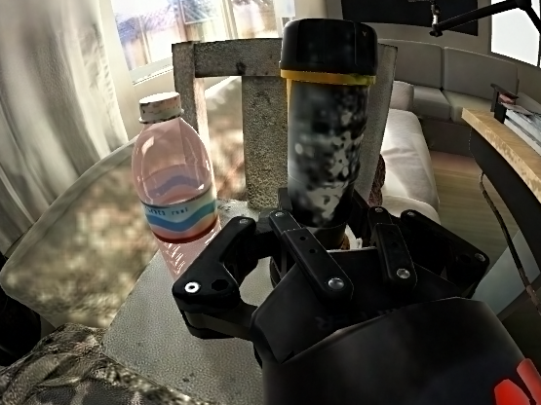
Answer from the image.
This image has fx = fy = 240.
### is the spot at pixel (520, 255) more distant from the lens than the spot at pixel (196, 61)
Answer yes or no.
Yes

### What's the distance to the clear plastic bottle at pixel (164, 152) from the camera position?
The clear plastic bottle at pixel (164, 152) is at a depth of 0.138 m.

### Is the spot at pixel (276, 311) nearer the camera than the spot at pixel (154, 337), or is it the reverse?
Of the spot at pixel (276, 311) and the spot at pixel (154, 337), the shallower in depth is the spot at pixel (276, 311).

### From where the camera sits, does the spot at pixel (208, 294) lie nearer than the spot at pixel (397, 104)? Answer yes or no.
Yes

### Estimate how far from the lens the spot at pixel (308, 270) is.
Relative to the camera, the spot at pixel (308, 270) sits at a depth of 0.080 m.

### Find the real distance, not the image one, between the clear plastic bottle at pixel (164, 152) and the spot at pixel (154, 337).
The distance of the clear plastic bottle at pixel (164, 152) from the spot at pixel (154, 337) is about 0.183 m.

